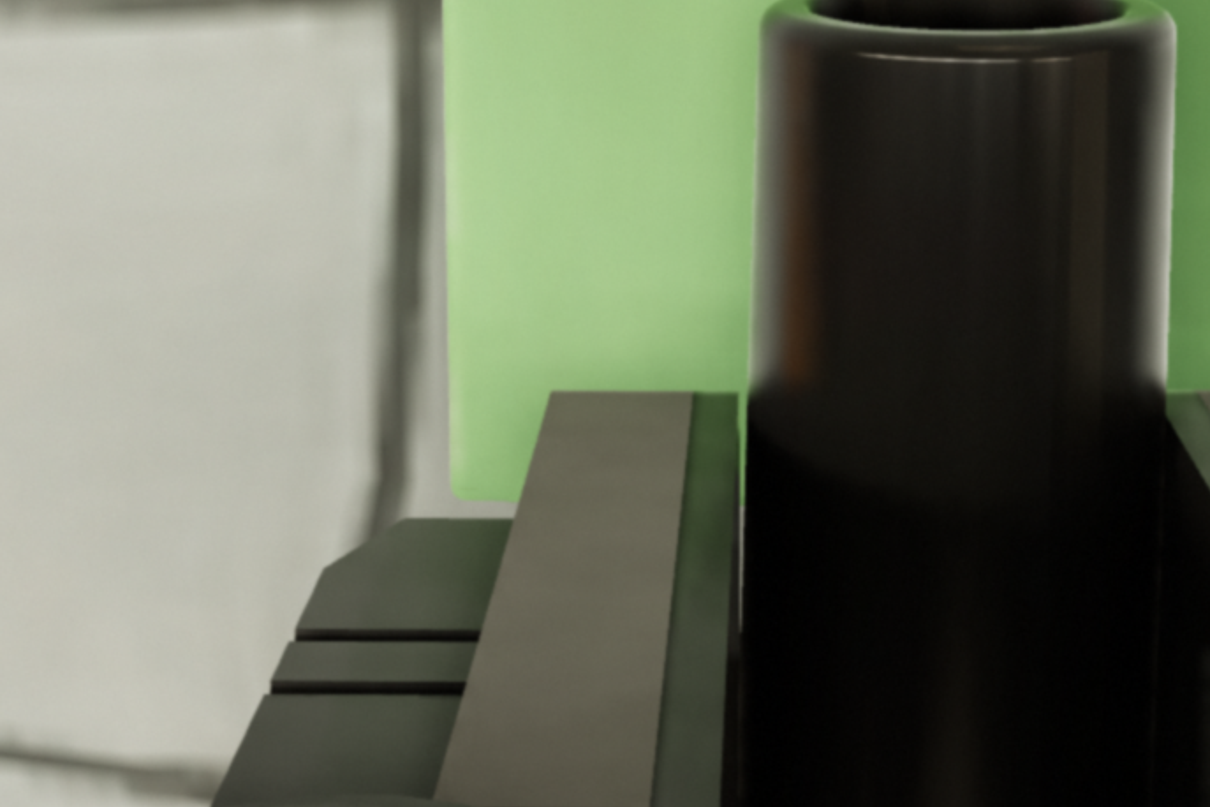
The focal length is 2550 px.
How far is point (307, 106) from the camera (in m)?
0.14
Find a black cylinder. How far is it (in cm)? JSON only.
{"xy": [929, 125], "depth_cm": 7.8}
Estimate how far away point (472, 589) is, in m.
0.08
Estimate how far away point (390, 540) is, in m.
0.09
